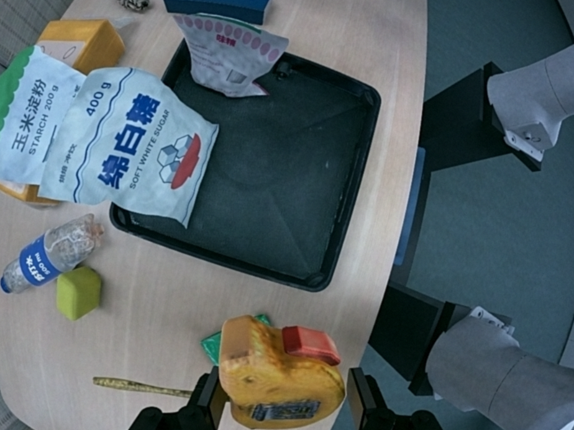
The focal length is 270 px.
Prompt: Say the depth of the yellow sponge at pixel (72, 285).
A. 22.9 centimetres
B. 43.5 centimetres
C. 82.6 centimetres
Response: A

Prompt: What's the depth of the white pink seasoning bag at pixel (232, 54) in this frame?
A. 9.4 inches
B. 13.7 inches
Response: A

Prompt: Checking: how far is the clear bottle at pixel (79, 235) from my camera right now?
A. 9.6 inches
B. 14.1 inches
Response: A

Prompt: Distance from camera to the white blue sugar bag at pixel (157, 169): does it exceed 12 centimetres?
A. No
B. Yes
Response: B

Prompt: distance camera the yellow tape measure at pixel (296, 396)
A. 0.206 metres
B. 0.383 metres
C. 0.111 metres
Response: C

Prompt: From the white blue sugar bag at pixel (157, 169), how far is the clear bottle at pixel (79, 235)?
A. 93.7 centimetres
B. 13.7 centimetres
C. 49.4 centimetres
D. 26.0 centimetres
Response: B

